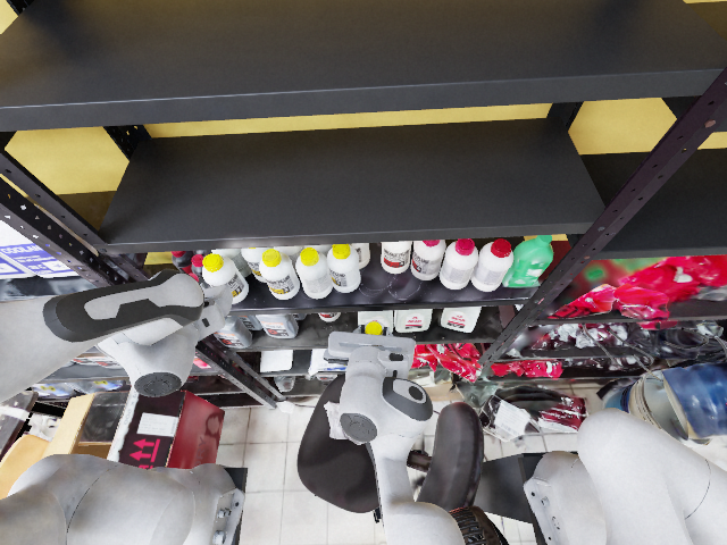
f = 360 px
farther from camera (the red packet at pixel column 593, row 305 vs point column 350, row 497):
Point column 350, row 497.
farther from camera (the crumpled plastic bag at pixel column 568, row 336 vs the white bottle at pixel column 449, row 277):
The crumpled plastic bag.
farther from camera (point column 660, row 195 vs point column 18, row 497):
Point column 660, row 195.
farther from camera (point column 63, row 400 vs point column 358, row 168):
Point column 63, row 400.
farther from camera (point column 80, row 478 vs point column 525, row 278):
Point column 525, row 278.
estimated 3D distance, the crumpled plastic bag at pixel column 568, row 336 to the red packet at pixel column 593, row 305:
0.40 m.
